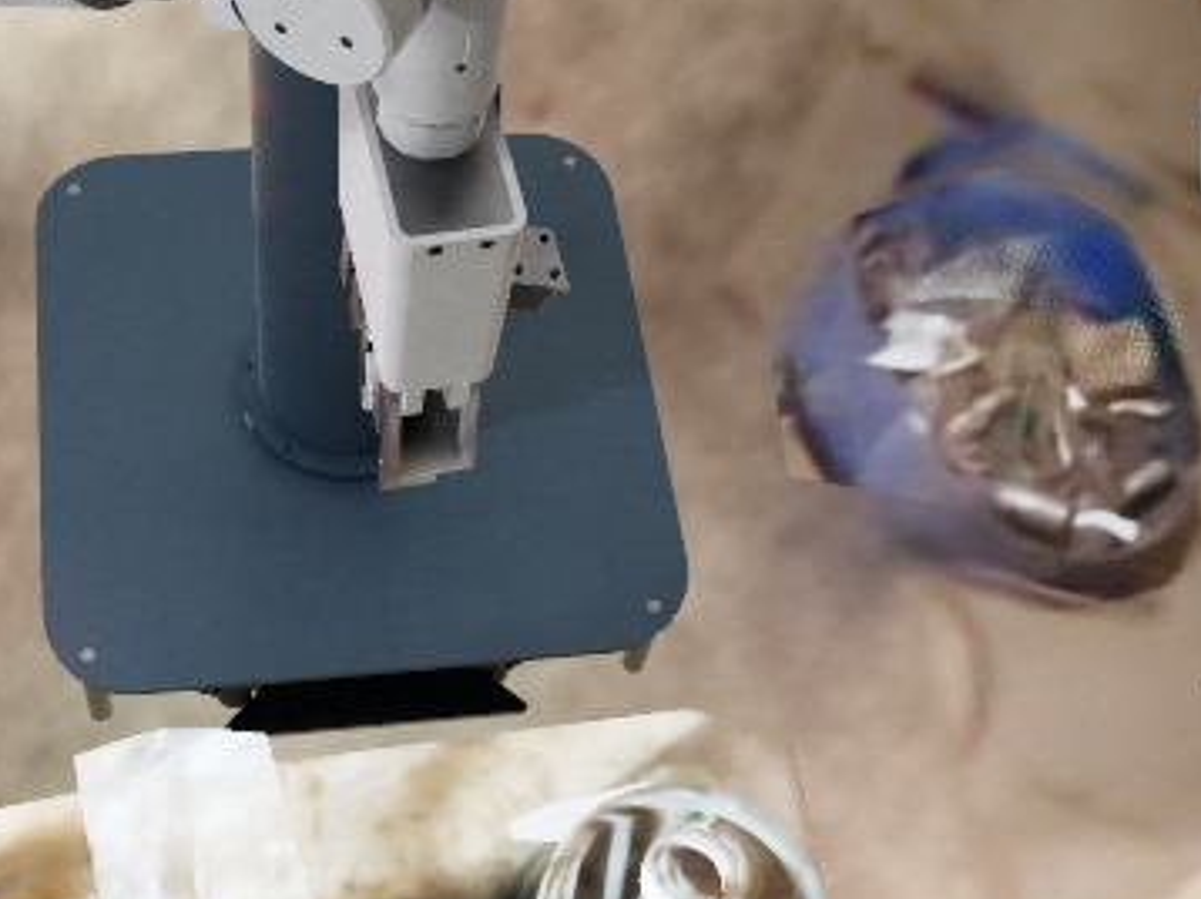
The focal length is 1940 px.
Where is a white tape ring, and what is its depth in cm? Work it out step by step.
Pixel: (686, 836)
Edge pixels: (641, 878), (737, 878)
Span in pixels = 737 - 641 = 96 px
Real span ≈ 4.4 cm
Distance from the camera = focal length · real span / span in pixels = 1940 · 4.4 / 96 = 88.9 cm
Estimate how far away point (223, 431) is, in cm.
164.8
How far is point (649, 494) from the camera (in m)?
1.647
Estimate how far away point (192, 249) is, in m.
1.740
